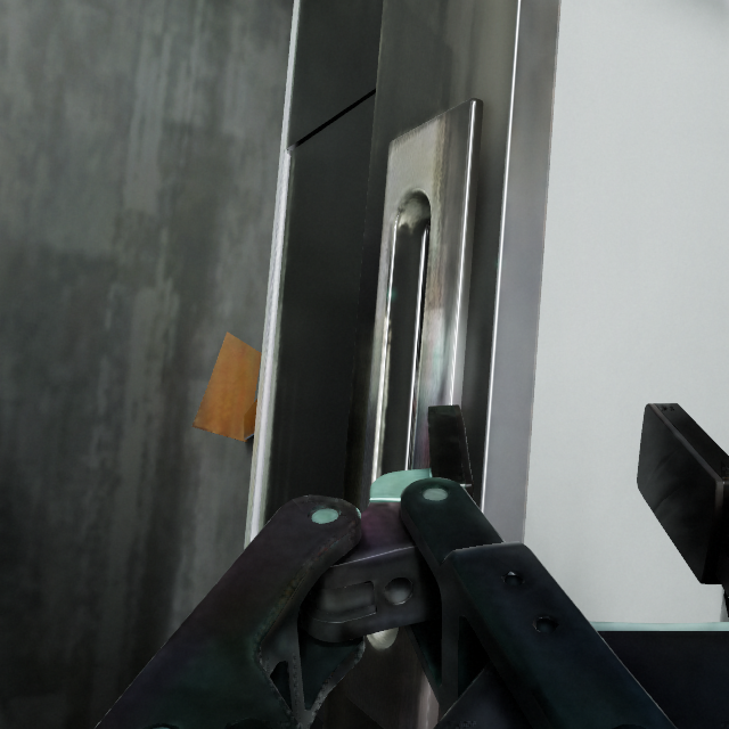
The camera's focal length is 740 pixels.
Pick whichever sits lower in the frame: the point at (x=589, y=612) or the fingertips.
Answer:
The point at (x=589, y=612).
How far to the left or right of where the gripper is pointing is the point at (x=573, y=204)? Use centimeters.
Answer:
Right 4.6 centimetres.
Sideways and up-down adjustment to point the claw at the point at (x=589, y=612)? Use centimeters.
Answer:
Right 5.6 centimetres, down 14.8 centimetres.
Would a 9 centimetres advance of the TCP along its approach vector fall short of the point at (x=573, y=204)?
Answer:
Yes.
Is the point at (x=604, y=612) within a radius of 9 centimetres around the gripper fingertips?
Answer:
No.
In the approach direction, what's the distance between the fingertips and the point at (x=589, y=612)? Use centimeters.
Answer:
12.1 centimetres.
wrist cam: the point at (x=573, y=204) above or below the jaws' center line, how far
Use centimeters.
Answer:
Up 2.5 centimetres.
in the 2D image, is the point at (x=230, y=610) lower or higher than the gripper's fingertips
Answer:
Lower.
